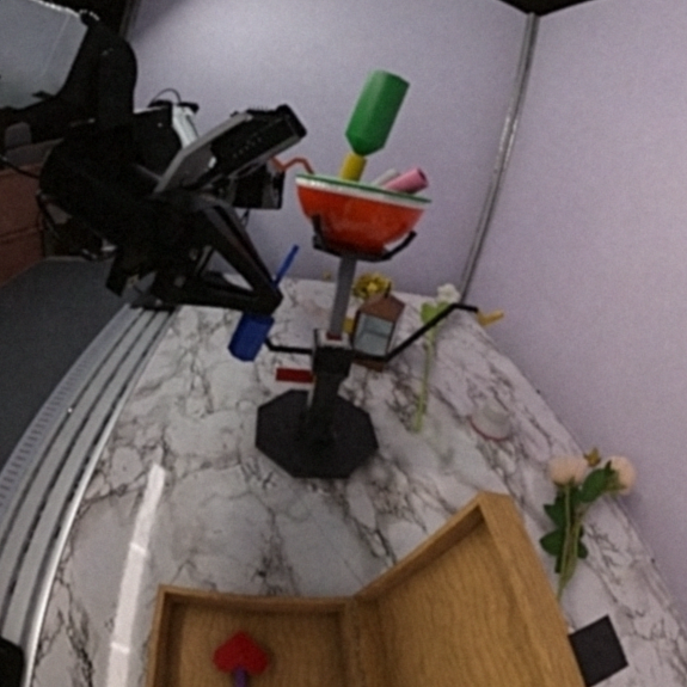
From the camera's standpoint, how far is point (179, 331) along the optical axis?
22.34 inches

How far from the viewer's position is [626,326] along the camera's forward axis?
0.452 metres

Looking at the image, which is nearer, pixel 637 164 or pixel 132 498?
pixel 132 498

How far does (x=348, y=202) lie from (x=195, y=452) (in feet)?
0.995

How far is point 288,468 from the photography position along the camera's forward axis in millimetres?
354

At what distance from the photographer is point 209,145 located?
0.176 m

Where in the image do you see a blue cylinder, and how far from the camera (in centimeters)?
(243,347), 23.7 centimeters

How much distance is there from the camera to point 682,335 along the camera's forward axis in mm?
339

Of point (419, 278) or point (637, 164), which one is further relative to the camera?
point (419, 278)

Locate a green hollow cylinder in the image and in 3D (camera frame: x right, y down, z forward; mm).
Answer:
(372,117), at (23, -187, 246)

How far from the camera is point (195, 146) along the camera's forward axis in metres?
0.166

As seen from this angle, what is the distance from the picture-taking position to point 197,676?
0.151 metres

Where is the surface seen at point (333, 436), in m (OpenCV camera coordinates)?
(-0.011, 0.111, 0.405)

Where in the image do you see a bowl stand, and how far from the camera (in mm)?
(341, 311), 338 mm

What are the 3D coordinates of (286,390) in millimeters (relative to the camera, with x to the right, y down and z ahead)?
(-81, 66, 486)

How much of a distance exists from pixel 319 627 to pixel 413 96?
3.350 feet

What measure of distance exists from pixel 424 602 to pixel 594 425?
51.1cm

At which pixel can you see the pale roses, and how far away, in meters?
[613,476], 0.349 meters

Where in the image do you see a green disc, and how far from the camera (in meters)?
(415, 178), 0.247 meters

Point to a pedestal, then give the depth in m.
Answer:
(301,447), 0.385 m

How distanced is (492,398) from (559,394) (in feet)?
0.791

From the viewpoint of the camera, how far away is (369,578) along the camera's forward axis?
0.264m

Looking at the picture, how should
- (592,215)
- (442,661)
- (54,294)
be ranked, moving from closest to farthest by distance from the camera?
(442,661) < (592,215) < (54,294)
